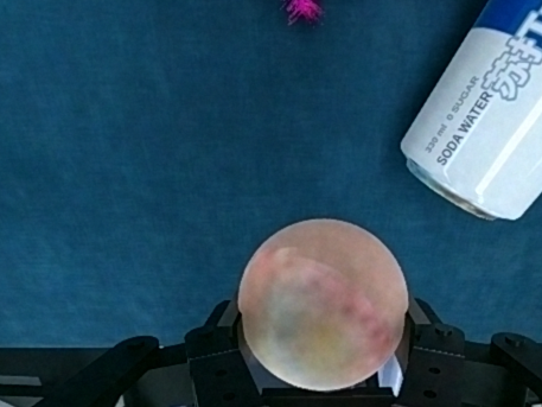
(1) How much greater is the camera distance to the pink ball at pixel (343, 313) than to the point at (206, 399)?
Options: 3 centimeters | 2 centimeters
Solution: 3 centimeters
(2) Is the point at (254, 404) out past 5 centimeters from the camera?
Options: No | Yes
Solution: Yes
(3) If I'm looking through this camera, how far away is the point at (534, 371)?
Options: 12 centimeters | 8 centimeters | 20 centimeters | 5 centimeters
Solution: 8 centimeters
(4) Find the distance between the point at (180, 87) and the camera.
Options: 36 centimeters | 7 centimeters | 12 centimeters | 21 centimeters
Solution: 21 centimeters
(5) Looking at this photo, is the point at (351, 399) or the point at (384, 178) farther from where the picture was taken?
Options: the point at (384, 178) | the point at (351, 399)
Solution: the point at (384, 178)
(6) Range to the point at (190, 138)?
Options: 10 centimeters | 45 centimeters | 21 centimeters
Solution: 21 centimeters
